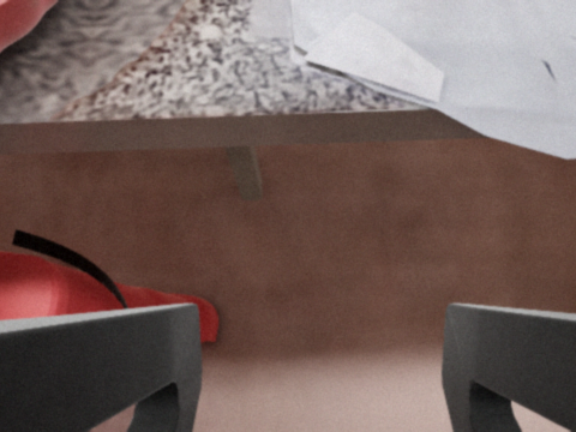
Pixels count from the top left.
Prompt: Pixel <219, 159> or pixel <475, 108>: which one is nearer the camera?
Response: pixel <475, 108>

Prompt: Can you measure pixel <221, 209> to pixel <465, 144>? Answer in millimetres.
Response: 503

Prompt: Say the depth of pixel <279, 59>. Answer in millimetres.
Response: 278

